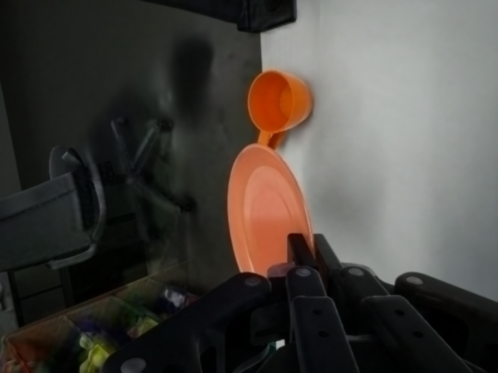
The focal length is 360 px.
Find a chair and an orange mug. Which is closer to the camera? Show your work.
Chair: pixel (66, 208), depth ≈ 146.0 cm
Orange mug: pixel (276, 90), depth ≈ 35.0 cm
Compare the depths: 35.0 < 146.0
Answer: orange mug
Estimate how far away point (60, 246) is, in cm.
142.6
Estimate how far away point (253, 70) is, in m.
1.355
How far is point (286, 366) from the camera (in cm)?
8.4
